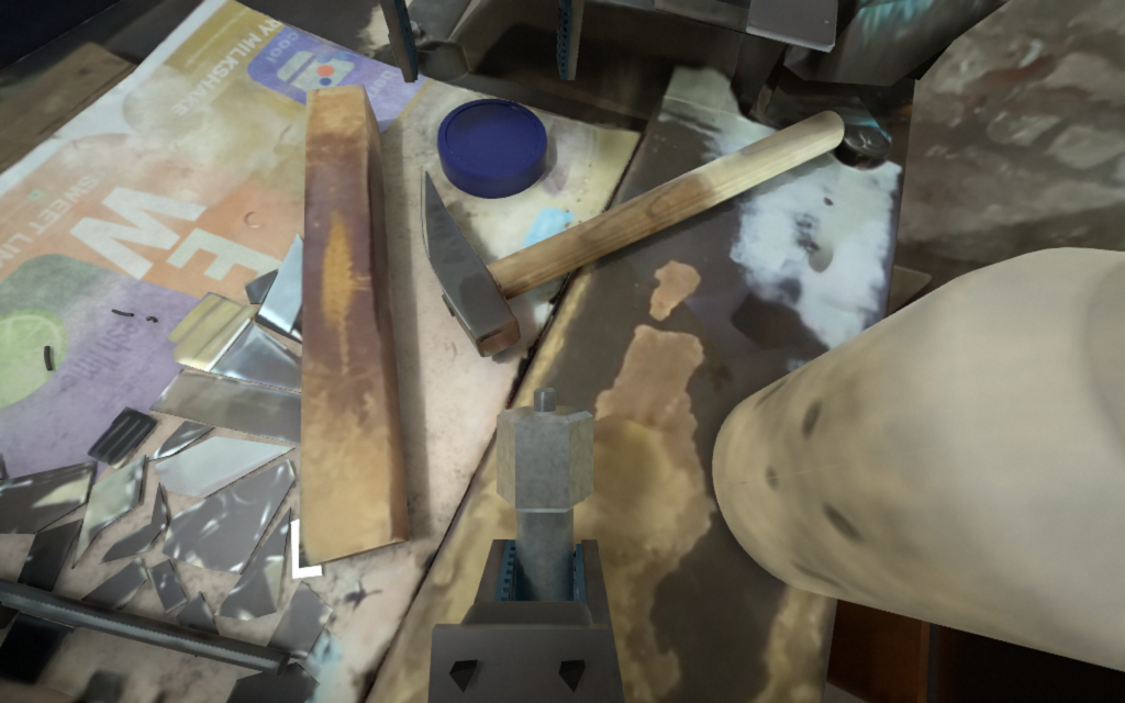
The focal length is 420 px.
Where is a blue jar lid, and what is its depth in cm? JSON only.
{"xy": [498, 141], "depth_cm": 30.6}
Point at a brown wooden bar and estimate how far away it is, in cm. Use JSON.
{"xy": [338, 158], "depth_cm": 27.4}
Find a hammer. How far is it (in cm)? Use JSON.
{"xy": [726, 176], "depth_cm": 27.5}
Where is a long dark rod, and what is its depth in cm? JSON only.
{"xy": [168, 637], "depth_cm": 18.8}
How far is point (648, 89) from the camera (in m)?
0.338
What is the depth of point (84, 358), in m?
0.245
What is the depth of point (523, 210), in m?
0.306
